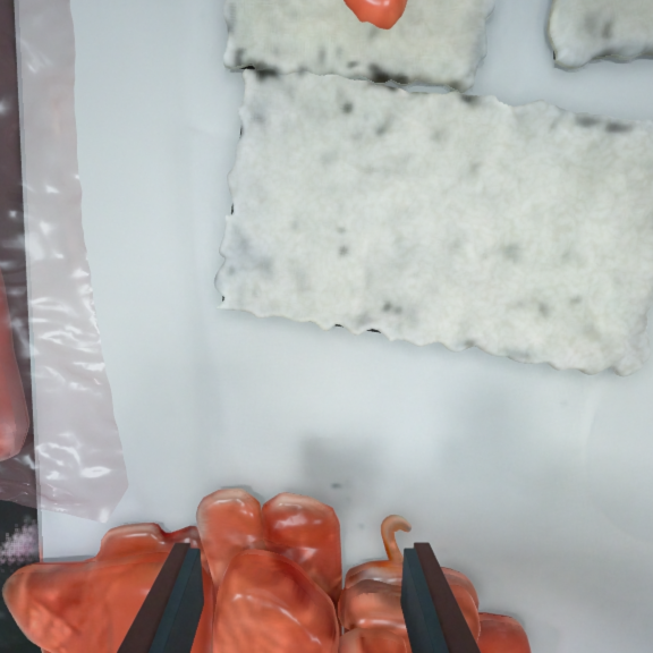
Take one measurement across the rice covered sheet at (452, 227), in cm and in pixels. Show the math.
Actual span ~ 10.4 cm
Opposite edges: (435, 342), (472, 95)
Span in pixels = sqrt((472 - 435)**2 + (342 - 95)**2) = 250 px
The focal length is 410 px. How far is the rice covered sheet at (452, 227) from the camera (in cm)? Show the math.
Depth = focal length * actual span / span in pixels = 410 * 10.4 / 250 = 17.1 cm
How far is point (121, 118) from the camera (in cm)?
18.5
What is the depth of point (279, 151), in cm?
17.6
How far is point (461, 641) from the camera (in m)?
0.085
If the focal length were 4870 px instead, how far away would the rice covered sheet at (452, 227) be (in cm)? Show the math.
Depth = focal length * actual span / span in pixels = 4870 * 10.4 / 250 = 202.6 cm
